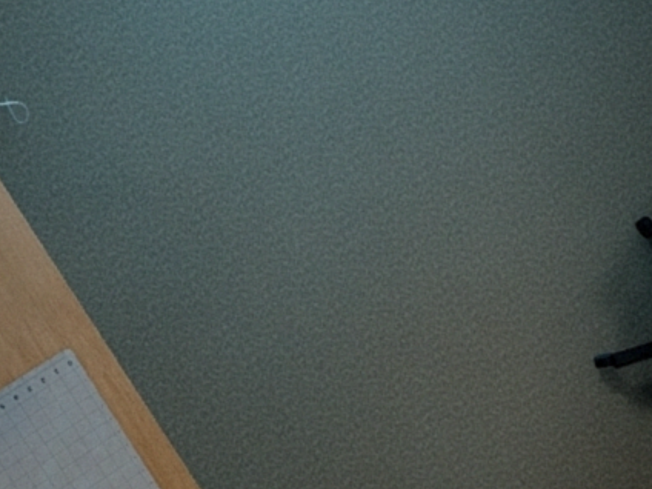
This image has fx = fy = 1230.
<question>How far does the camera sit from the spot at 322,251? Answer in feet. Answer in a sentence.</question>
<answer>It's roughly 10.0 ft from the lens.</answer>
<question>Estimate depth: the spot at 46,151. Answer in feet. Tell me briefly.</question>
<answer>Around 9.5 ft.</answer>
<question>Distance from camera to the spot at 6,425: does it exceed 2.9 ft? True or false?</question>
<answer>true</answer>
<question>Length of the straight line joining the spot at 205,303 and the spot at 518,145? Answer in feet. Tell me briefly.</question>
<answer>Just about 3.0 ft.</answer>
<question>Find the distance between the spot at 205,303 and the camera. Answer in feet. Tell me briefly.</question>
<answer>9.8 ft from the camera.</answer>
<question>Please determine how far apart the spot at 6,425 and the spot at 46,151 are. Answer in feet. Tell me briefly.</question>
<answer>approx 3.4 ft</answer>
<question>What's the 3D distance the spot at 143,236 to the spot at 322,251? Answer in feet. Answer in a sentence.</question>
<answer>I get 1.5 ft.</answer>
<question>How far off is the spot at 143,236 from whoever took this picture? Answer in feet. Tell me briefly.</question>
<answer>9.7 ft from the camera.</answer>
